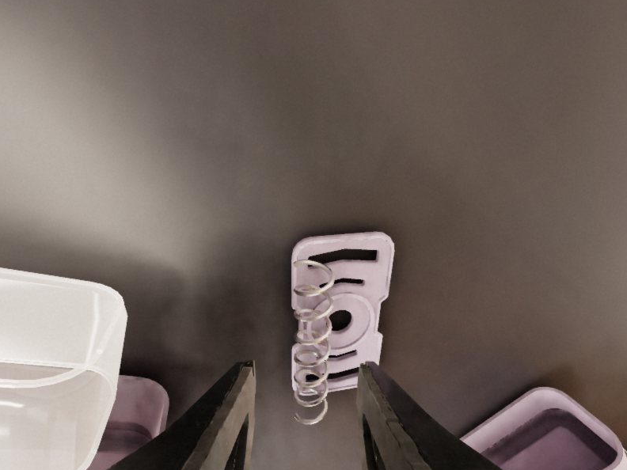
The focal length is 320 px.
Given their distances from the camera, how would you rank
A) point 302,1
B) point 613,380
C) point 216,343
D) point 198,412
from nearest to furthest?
1. point 198,412
2. point 302,1
3. point 216,343
4. point 613,380

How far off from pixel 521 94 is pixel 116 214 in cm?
12.4

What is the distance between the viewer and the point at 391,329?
12.6 centimetres

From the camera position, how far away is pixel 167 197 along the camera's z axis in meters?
0.087

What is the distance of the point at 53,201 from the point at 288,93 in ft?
0.220

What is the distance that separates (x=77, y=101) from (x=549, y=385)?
8.86 inches

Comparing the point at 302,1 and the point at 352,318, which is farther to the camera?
the point at 352,318

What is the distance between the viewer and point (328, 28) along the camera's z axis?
0.280ft

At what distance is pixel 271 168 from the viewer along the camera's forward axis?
93 millimetres

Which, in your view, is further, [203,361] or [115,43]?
[203,361]

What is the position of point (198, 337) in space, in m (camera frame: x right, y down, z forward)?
(-0.039, 0.035, 0.104)

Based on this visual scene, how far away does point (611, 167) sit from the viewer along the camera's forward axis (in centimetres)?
12.7

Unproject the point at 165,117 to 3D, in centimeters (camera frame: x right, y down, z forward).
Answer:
(-3.7, -2.9, 8.1)

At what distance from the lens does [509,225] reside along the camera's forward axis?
0.406 ft

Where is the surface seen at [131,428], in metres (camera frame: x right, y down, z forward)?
(-0.067, 0.071, 0.108)

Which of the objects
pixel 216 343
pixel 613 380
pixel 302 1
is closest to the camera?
pixel 302 1

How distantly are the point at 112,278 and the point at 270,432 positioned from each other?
0.293ft

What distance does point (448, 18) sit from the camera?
0.093 m

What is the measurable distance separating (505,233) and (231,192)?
0.326ft

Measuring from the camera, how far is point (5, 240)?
0.079 metres

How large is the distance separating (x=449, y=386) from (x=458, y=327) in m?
0.033

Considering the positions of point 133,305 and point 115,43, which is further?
point 133,305

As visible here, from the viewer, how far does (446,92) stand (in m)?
0.100
